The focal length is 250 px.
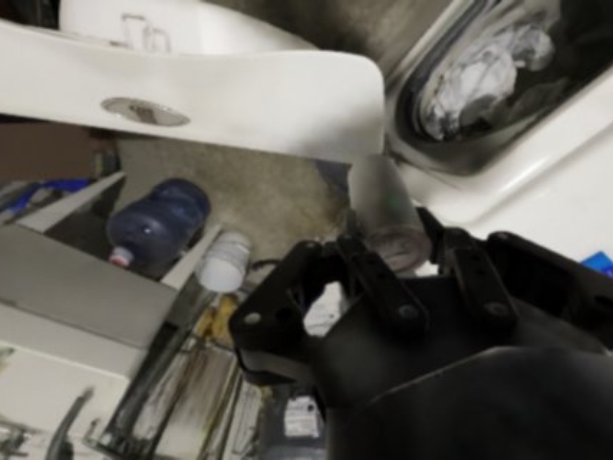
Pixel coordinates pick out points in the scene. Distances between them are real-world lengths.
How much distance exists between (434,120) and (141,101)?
2.182 ft

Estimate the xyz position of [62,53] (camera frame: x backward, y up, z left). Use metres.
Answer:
(-0.259, 0.162, 0.221)

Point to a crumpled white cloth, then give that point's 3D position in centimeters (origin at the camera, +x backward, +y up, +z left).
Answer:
(521, 48), at (-54.8, 42.9, -51.2)

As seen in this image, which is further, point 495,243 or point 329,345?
point 495,243

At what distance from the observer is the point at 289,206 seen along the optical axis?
135.8cm

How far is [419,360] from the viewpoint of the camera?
6.4 centimetres

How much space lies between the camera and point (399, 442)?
3.6cm

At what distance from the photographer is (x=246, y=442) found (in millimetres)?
1186

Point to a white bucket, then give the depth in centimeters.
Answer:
(236, 247), 138.4 centimeters

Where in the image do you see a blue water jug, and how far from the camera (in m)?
(162,239), 1.053 m

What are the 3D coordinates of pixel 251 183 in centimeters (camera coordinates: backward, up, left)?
(-130.7, 23.5, 25.5)

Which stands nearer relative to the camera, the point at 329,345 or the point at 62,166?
the point at 329,345

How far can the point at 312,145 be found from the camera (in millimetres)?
318

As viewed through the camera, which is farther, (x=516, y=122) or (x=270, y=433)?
(x=270, y=433)

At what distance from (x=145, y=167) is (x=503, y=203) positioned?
1.472 metres

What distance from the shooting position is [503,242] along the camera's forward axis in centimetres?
10.5

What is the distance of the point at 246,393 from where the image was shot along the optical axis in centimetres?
133.3

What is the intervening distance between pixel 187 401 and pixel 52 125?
127.3 centimetres

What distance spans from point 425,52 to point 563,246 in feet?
1.798

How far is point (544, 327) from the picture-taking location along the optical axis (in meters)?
0.068
